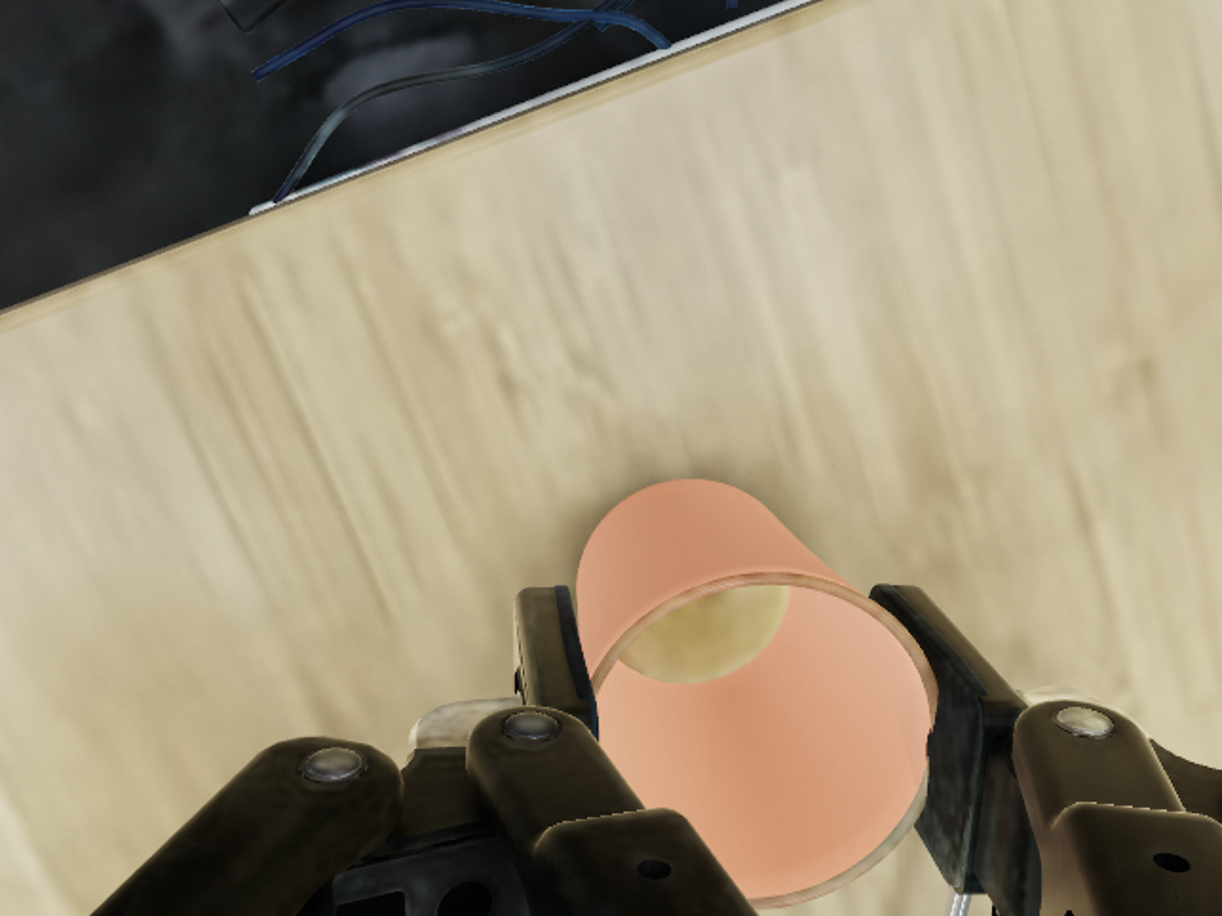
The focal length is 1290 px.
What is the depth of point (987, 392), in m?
0.193
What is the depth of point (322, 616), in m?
0.199
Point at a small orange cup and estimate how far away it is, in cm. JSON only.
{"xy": [844, 747], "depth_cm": 16.3}
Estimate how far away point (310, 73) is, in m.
0.885
